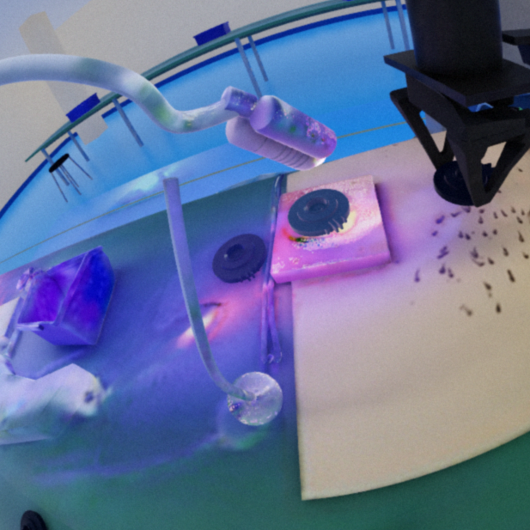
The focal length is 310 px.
The dark disc at (312,205) — how wide is it in reality? (Unit: meters) Return JSON.
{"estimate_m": 0.054}
I'd like the distance from the camera to the dark disc at (312,205). (Unit: meters) Return JSON.
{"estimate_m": 0.270}
Which sits in front relative to the camera, the cable at (265,355) or the pink block? Return JSON.
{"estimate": "cable"}
Which is nearer to us in this shot, the lamp at (289,144) or the purple box at (75,301)? Return JSON.
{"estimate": "lamp"}
